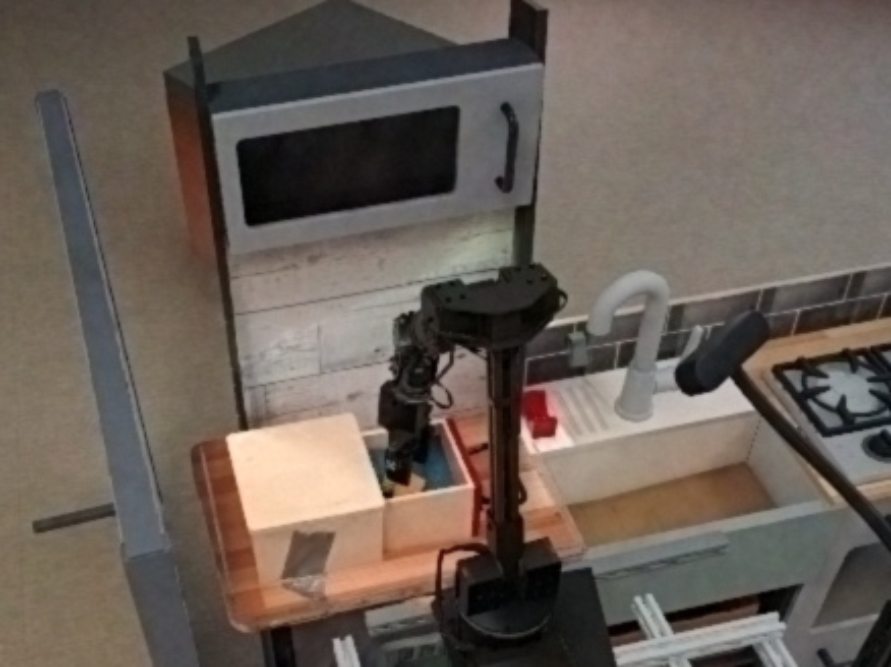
The real width of the light wooden drawer cabinet @ x=302, y=466 is roughly 15.0 centimetres.
The tap spout appears at a camera distance of 122.4 centimetres.
Seen from the camera, the microwave door @ x=409, y=173 lies at a depth of 105.9 centimetres.
